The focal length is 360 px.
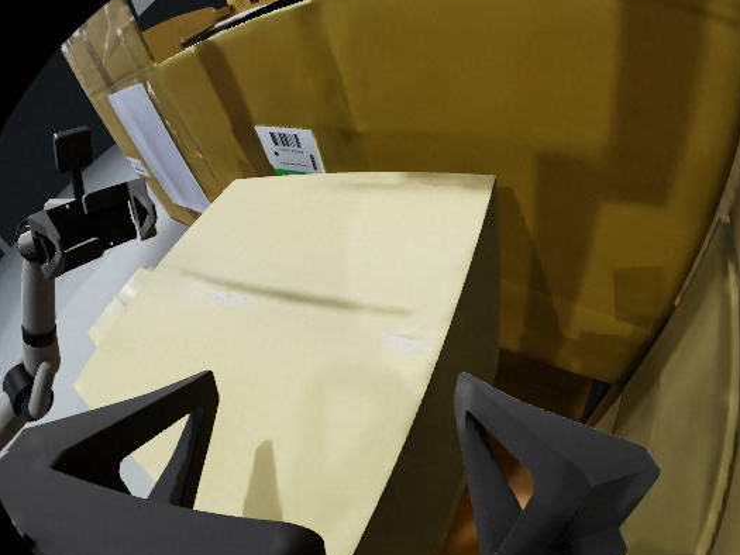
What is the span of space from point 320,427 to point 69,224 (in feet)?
1.14

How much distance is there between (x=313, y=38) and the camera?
0.23 metres

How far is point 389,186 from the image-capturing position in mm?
245

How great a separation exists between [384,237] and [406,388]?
9.7 cm

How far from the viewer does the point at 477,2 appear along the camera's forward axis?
15.4 cm

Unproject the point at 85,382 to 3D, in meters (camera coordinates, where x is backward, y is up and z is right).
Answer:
(-0.203, -0.078, -0.217)

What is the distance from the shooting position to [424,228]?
8.05 inches

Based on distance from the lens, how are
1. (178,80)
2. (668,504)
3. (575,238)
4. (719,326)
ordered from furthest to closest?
(178,80) > (575,238) > (719,326) > (668,504)

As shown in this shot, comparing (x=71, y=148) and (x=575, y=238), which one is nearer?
(x=575, y=238)

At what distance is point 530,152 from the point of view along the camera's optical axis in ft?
0.70

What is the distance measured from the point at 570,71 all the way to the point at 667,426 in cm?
21.8

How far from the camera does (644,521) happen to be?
0.12 metres

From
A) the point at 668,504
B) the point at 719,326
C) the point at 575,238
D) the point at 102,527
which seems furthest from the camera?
the point at 575,238

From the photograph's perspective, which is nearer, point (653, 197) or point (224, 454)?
point (224, 454)

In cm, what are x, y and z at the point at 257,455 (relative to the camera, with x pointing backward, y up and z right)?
(-13.7, -7.8, -4.9)

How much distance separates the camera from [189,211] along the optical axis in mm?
708

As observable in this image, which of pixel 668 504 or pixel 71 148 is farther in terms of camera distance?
pixel 71 148

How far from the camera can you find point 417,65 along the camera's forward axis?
8.25 inches

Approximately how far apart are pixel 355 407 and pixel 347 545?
0.188 feet

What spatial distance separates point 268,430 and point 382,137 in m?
0.23

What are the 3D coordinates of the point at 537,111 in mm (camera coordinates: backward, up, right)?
(-188, 102, 103)

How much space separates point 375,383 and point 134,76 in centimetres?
56.5

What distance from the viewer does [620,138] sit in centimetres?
16.5
